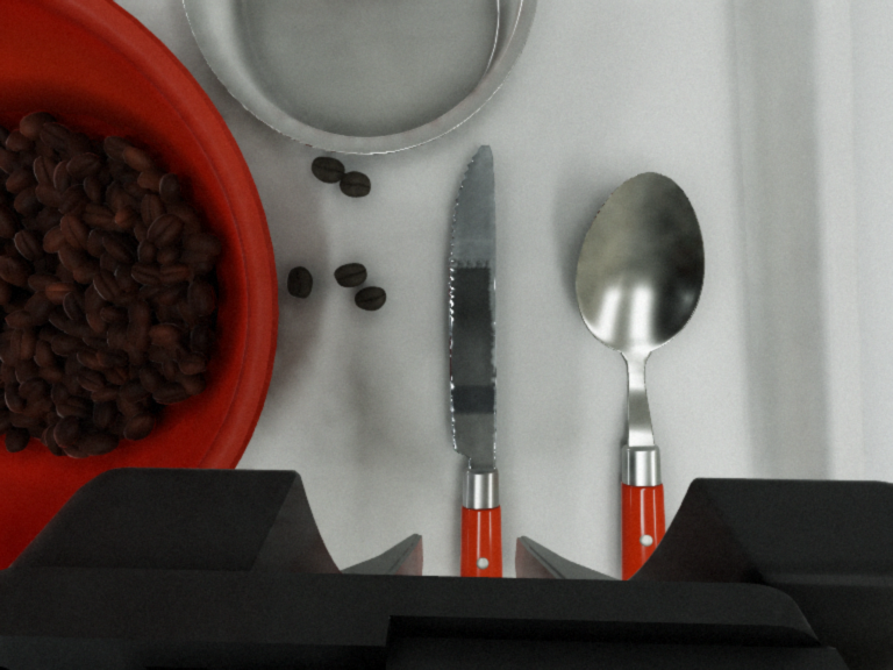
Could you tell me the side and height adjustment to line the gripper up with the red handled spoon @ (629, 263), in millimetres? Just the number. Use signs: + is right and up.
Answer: (+54, +65)
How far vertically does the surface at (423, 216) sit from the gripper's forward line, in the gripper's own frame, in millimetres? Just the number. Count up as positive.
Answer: +78
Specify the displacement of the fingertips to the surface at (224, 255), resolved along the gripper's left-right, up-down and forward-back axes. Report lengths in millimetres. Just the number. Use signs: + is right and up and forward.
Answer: (-80, +70, +54)
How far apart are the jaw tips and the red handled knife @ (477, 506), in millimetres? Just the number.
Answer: 32
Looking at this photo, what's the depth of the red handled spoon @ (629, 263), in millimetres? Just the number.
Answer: 175
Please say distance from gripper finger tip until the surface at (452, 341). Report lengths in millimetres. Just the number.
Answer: 67
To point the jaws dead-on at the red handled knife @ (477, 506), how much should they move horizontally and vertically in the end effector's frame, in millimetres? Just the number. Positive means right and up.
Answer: (+3, -14)
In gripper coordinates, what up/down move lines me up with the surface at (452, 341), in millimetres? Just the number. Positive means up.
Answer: +40
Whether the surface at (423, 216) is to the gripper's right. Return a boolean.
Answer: false
